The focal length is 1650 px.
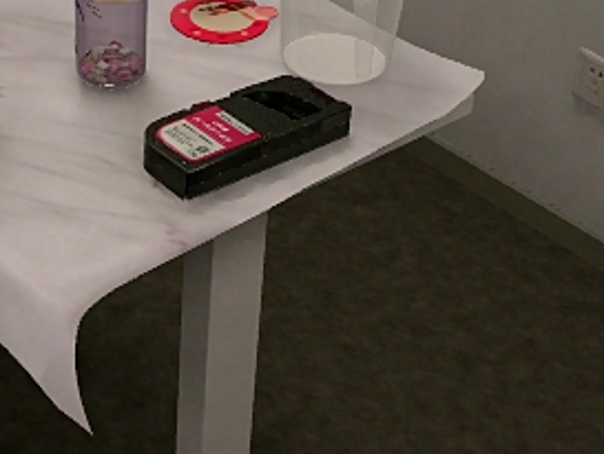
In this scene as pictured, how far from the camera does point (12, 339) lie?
147.7 cm

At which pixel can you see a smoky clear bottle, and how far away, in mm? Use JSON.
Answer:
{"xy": [116, 38], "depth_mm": 1740}

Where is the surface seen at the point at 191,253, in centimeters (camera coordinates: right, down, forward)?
(-12.2, 2.9, 182.1)

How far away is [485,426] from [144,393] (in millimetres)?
509

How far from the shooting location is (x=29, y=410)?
95.08 inches

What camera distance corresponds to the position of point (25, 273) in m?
1.510

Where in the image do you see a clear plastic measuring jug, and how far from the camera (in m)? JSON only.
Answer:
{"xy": [346, 7], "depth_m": 1.755}

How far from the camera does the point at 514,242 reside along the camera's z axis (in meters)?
2.849

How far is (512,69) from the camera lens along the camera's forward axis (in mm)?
2800

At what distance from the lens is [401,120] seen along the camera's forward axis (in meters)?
1.775

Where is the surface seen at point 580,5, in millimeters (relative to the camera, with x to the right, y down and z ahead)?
(446, -354, 2636)

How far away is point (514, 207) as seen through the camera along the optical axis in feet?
9.530

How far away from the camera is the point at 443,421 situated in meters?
2.462

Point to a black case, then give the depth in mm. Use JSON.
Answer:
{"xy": [191, 171], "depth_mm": 1599}
